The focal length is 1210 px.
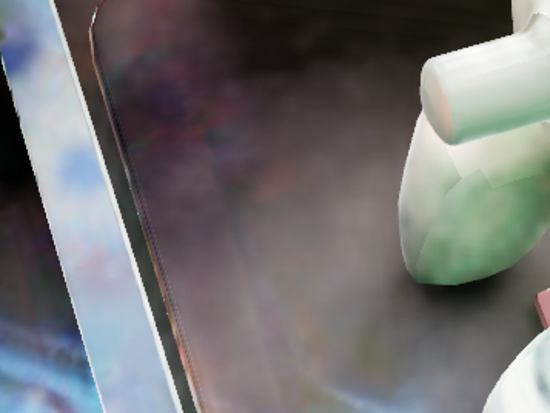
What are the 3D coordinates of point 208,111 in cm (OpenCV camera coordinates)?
(-1.3, -1.8, 23.1)

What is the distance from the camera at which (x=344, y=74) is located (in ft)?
0.766

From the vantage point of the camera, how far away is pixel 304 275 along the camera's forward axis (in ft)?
0.724

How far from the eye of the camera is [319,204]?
0.738 feet

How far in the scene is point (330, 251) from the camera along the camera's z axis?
22.2 centimetres

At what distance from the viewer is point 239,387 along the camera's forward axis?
0.702ft

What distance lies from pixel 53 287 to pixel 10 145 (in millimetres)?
27

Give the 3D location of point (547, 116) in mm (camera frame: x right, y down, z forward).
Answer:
(26, -9, 119)

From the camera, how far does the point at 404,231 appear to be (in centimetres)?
19.5

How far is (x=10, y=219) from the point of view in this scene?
0.730 ft

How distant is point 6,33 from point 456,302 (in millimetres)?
97

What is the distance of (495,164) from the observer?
0.161 meters

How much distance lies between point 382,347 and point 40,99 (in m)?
0.084

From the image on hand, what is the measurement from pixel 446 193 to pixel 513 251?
3.6cm

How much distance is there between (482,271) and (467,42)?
0.050 m

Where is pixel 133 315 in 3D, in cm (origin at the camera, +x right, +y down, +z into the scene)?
(-1.8, 1.4, 15.4)

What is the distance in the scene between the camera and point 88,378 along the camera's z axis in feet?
0.699

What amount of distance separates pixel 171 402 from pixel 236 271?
0.072 m
